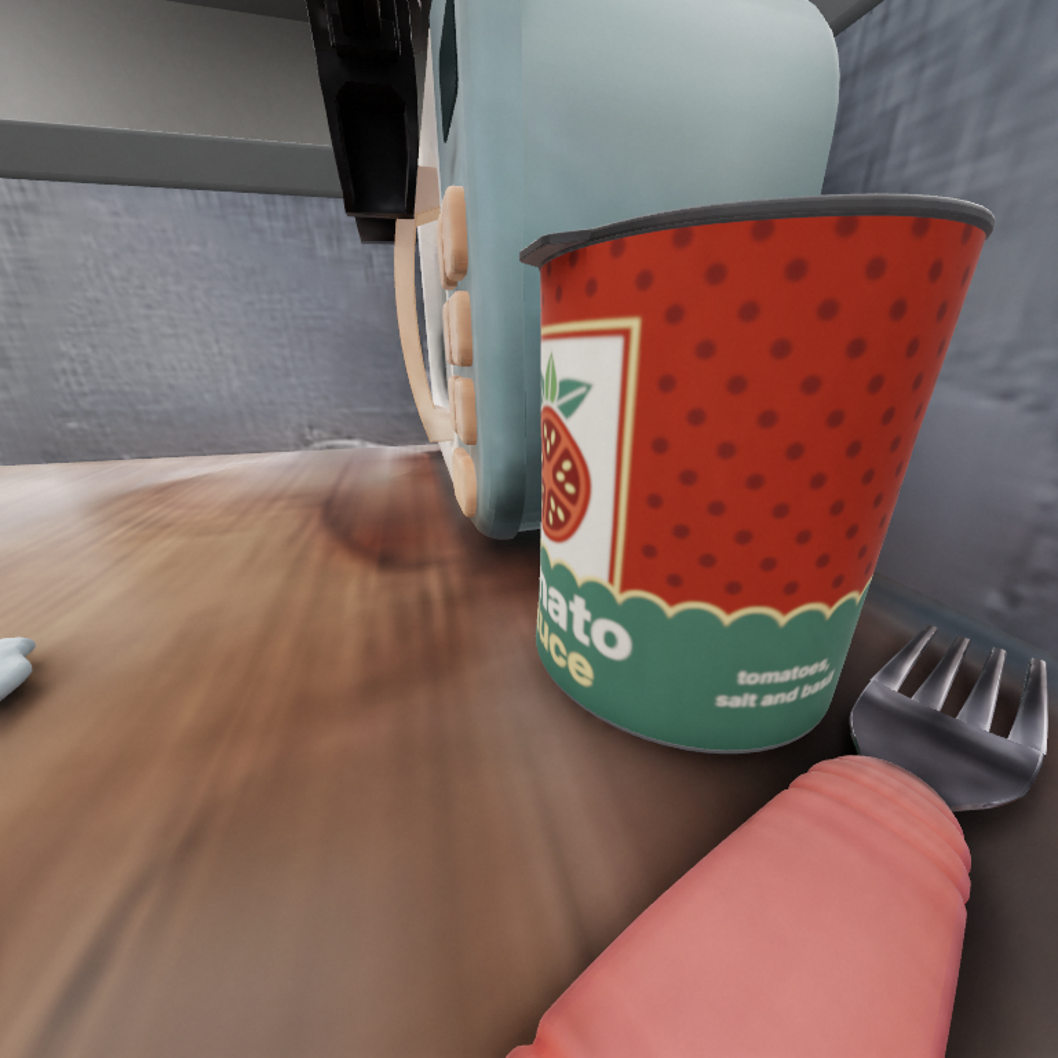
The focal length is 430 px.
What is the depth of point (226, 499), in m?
0.20
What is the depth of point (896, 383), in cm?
5.1
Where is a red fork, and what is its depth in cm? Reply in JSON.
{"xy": [858, 925], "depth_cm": 3.8}
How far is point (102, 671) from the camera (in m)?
0.09
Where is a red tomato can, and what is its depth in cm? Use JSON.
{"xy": [807, 382], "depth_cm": 5.0}
